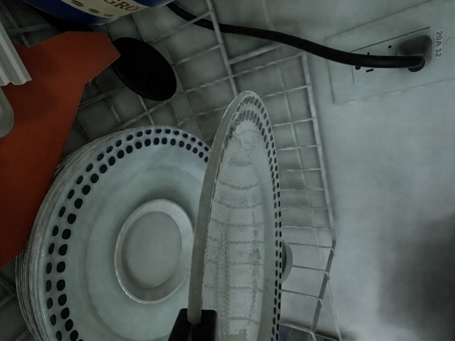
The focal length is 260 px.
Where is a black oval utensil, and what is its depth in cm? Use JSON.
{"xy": [156, 82], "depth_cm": 32.1}
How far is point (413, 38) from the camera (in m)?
0.244
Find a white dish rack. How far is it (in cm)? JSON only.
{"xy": [302, 53], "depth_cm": 28.1}
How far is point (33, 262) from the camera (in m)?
0.180
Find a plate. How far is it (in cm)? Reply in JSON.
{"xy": [242, 228], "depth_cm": 21.6}
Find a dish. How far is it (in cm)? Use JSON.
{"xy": [138, 261], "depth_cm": 25.7}
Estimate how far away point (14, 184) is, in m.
0.182
